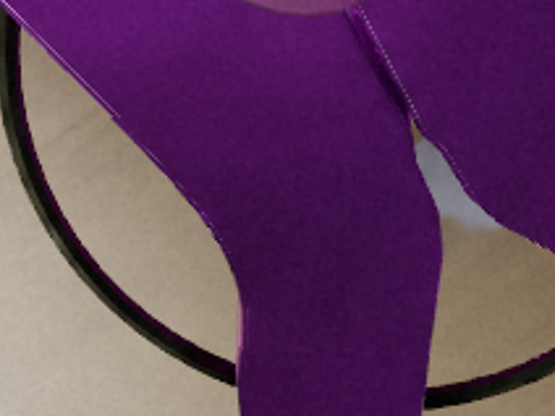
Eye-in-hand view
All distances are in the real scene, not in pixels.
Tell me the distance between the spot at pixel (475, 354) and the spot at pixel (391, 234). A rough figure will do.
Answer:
Approx. 11 cm
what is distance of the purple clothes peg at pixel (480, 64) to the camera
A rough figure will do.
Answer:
Approx. 12 cm
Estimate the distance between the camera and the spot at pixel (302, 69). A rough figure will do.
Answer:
Approx. 12 cm
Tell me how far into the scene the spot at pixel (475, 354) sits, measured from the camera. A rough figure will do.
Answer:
Approx. 24 cm
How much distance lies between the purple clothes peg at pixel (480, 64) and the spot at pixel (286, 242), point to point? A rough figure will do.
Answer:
Approx. 2 cm
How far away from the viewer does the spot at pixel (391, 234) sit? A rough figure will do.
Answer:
Approx. 13 cm
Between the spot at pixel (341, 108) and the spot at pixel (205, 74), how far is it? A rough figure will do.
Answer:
Approx. 1 cm
